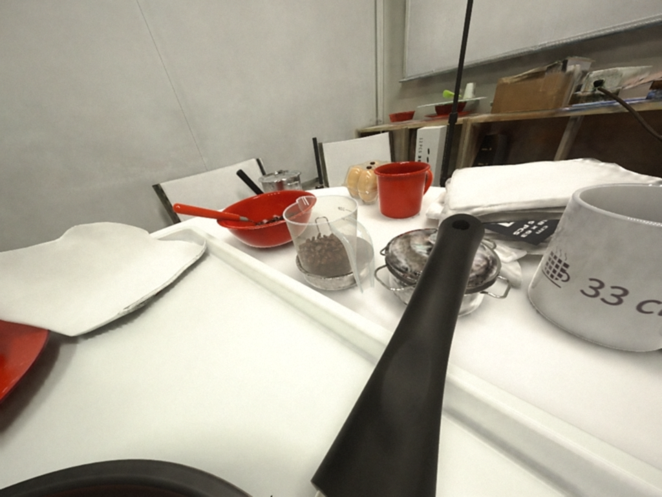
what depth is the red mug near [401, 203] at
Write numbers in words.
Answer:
three hundred sixty-one millimetres
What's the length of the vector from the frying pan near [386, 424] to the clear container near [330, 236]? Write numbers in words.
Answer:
one hundred fifty-three millimetres
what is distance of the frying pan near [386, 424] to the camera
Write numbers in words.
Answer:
eighty-three millimetres
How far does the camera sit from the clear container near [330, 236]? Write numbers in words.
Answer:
two hundred twelve millimetres
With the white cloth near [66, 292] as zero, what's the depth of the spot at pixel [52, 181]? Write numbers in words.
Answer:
four hundred fifty-five millimetres
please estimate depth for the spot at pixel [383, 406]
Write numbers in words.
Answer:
eighty-seven millimetres
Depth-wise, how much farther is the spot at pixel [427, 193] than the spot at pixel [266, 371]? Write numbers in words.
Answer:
two hundred ninety-nine millimetres
